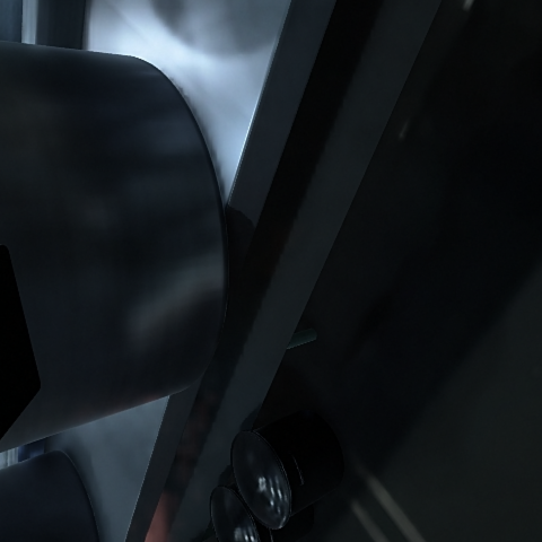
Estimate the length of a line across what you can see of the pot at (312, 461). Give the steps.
Actual size ≈ 25.6 cm
Edges: (285, 415), (322, 496)
Size in pixels = √((322 − 285)² + (496 − 415)²) = 89 px
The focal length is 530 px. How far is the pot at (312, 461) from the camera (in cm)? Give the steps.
Distance = focal length × actual size / size in pixels = 530 × 25.6 / 89 = 152.4 cm
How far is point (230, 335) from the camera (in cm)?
126.3
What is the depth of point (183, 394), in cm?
60.3
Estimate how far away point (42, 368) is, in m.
0.366
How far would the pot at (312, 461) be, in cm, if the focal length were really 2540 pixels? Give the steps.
Distance = focal length × actual size / size in pixels = 2540 × 25.6 / 89 = 730.6 cm
